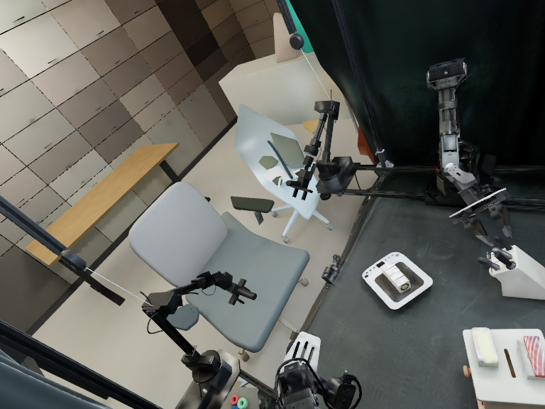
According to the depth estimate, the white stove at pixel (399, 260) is 105.2 centimeters from the camera.
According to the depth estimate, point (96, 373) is 55.8 centimeters from the camera.
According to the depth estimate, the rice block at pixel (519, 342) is 67.5 centimeters from the camera.
